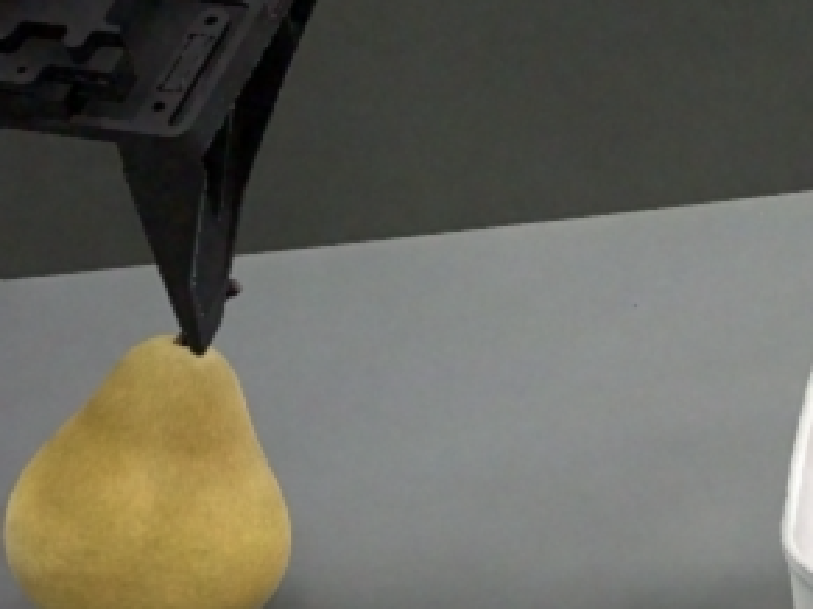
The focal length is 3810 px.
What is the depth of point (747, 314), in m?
1.289
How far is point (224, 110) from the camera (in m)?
0.921
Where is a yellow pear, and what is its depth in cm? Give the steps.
Location: (174, 476)
Edges: (64, 424), (264, 603)
Span in the image = √((264 - 64)² + (603 - 424)²) = 268 px
Actual span ≈ 7.1 cm
Depth = focal length × actual span / span in the image = 3810 × 7.1 / 268 = 100.9 cm
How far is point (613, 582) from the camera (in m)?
1.081
